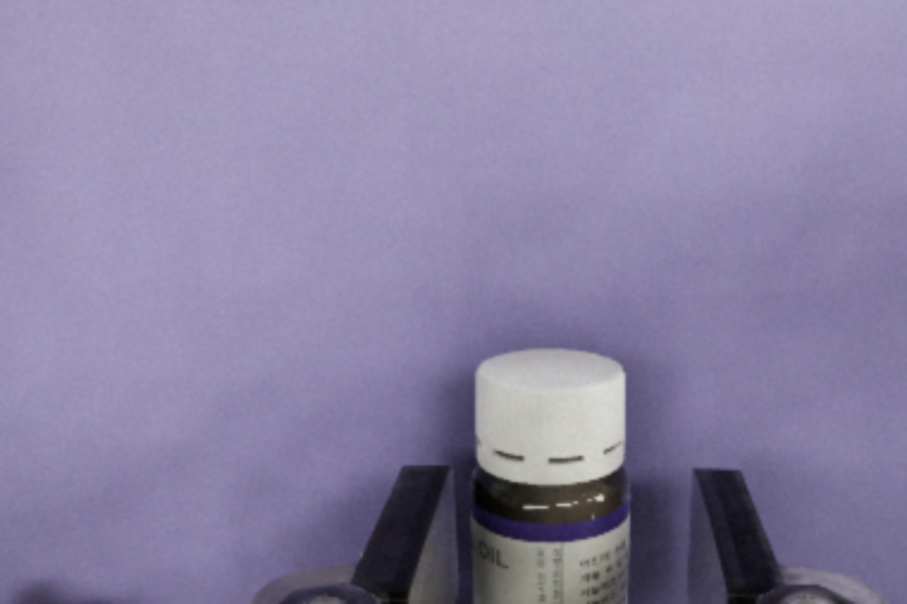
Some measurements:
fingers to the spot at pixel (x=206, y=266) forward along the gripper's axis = 1.3 cm
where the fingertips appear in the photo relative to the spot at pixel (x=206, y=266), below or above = below
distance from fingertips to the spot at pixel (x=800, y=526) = 4.0 cm
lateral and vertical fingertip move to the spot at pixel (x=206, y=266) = 5.6 cm left, 3.7 cm up
